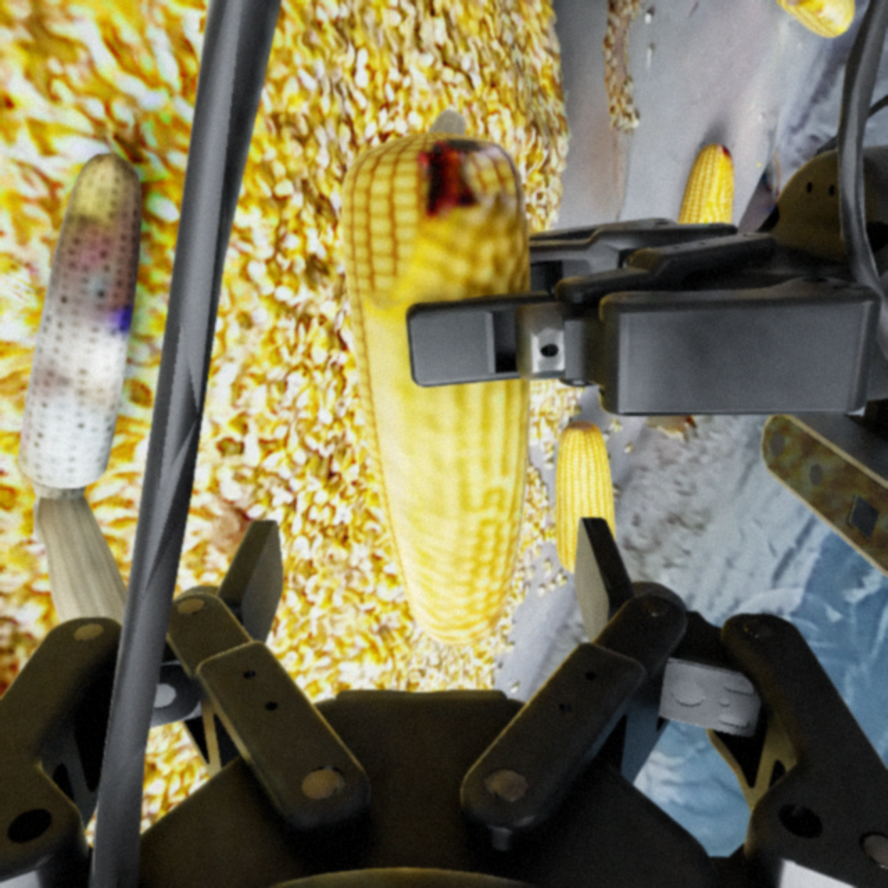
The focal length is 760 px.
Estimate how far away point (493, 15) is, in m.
0.446
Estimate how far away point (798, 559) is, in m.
0.689
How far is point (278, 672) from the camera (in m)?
0.128
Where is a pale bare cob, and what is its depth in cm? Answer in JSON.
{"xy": [58, 383], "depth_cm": 27.6}
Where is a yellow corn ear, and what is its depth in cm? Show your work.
Pixel: (702, 189)
Edges: (685, 183), (733, 183)
Size in the image = 733 - 685 = 48 px
Actual size ≈ 4.5 cm
Depth = focal length × actual size / size in the image = 760 × 4.5 / 48 = 71.2 cm
